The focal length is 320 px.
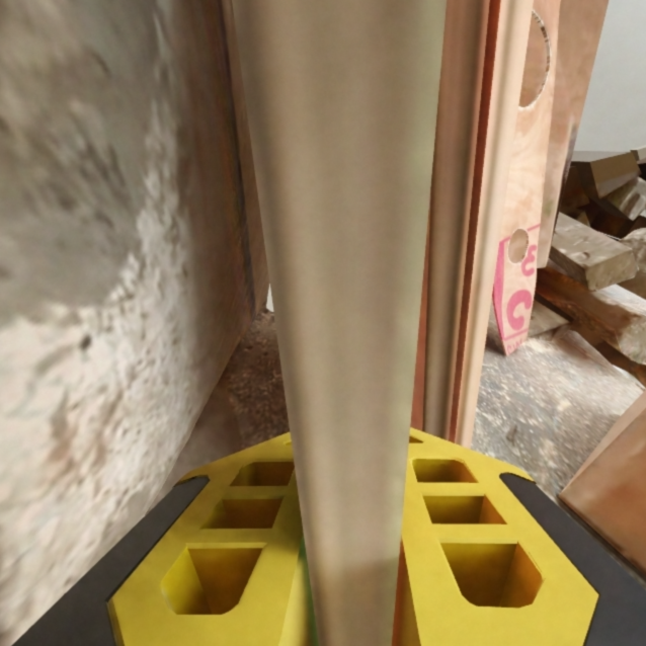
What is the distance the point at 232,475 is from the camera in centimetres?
6.4

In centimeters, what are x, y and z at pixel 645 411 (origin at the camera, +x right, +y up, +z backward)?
(28.6, -7.9, -26.0)

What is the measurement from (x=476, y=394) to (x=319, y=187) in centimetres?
11.9

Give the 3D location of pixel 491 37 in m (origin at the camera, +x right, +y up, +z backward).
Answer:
(0.040, 0.067, -0.070)

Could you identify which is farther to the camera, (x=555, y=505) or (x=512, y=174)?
(x=512, y=174)

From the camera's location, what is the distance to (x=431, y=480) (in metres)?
0.07

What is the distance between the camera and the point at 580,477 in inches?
12.07

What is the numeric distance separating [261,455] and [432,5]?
0.241 feet

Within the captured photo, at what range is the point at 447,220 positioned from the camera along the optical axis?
3.69 inches

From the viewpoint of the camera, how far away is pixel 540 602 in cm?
3.3

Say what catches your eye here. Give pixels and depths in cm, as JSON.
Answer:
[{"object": "plywood panel", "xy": [366, 43], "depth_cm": 1.8}]

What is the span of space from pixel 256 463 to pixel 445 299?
77 millimetres

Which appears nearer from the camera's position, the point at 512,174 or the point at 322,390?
the point at 322,390

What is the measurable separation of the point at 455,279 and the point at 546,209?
29.23 inches

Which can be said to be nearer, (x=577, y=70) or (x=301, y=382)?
(x=301, y=382)

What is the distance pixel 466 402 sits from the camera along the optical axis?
121mm

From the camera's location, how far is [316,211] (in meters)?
0.02

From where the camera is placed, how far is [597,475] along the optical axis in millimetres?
294
